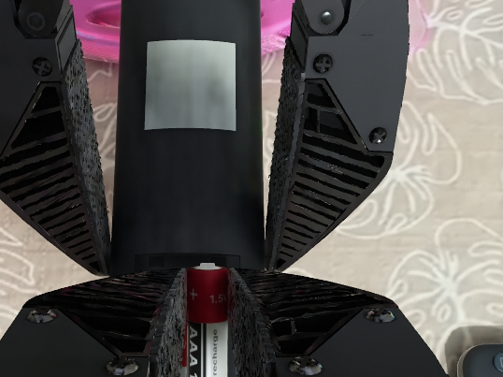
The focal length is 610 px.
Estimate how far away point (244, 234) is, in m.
0.18
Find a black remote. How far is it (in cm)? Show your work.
Pixel: (182, 150)
Edges: (116, 125), (262, 122)
Apparent span = √((262 - 116)² + (125 - 122)²) = 146 px
Physical span ≈ 4.7 cm
Distance from the camera = focal length × physical span / apparent span = 610 × 4.7 / 146 = 19.6 cm
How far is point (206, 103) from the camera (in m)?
0.19
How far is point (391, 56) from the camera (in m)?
0.14
